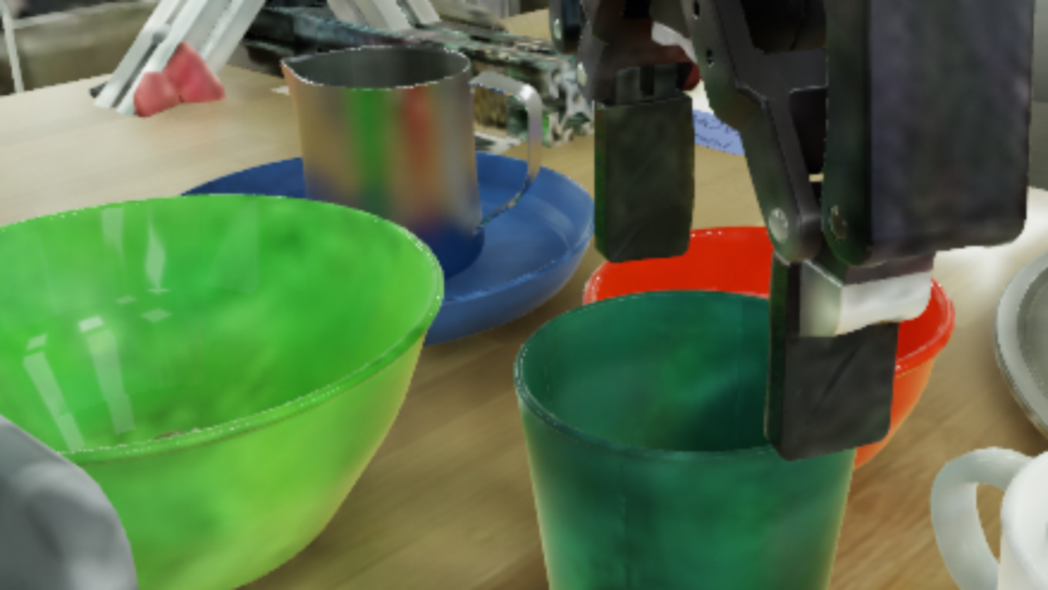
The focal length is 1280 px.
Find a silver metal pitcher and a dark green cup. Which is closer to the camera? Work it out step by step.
Silver metal pitcher: at (368, 123), depth ≈ 46.9 cm
Dark green cup: at (645, 586), depth ≈ 25.2 cm
Depths: 25.2 < 46.9
Closer: dark green cup
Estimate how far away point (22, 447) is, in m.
0.147
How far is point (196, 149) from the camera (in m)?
0.677
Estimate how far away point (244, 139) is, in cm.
69.2
